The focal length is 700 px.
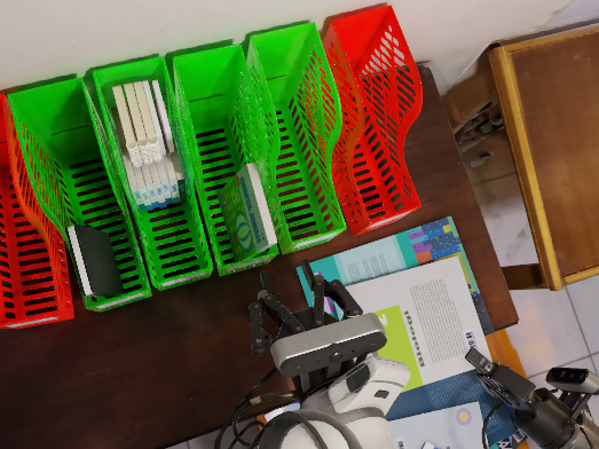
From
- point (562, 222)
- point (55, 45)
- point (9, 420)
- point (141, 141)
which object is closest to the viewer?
point (55, 45)

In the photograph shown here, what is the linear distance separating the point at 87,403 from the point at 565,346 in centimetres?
152.3

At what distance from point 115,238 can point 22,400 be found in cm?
25.7

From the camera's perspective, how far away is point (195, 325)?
106.0 centimetres

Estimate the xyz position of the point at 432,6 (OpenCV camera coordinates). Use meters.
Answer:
(0.183, -0.300, 0.945)

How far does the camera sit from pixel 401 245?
111.5 centimetres

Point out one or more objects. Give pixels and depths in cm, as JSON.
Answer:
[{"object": "green basket", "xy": [55, 99], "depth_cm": 83.6}, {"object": "red basket", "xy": [351, 32], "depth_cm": 91.4}]

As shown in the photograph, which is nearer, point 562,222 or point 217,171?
point 217,171

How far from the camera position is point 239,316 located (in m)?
1.071

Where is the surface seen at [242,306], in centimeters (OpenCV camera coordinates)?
(-8.7, 12.4, 107.4)

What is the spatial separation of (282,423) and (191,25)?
43.9cm

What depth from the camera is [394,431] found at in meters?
1.241

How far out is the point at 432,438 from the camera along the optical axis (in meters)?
1.248

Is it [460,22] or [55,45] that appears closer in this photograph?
[55,45]

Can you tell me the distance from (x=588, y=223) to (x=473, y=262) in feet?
0.808

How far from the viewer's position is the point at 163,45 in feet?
2.661

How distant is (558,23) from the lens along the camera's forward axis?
1211 millimetres

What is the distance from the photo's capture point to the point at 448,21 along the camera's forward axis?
1.025 metres
